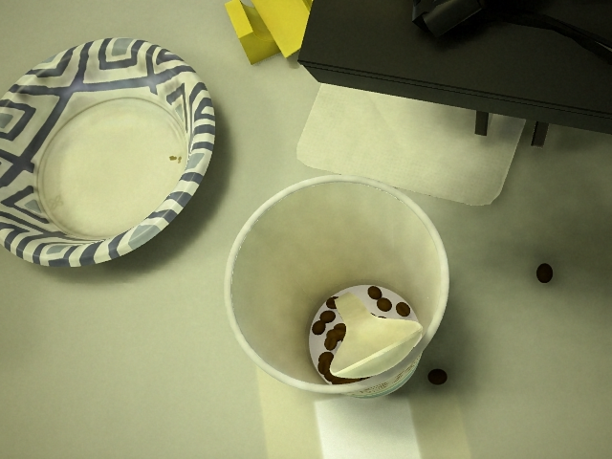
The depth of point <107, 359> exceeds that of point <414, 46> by 194 mm.
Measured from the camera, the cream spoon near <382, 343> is 270 mm away.
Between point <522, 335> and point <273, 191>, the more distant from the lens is point <273, 191>.
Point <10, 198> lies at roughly 429 mm from the camera.
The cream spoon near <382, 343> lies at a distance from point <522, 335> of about 127 mm.
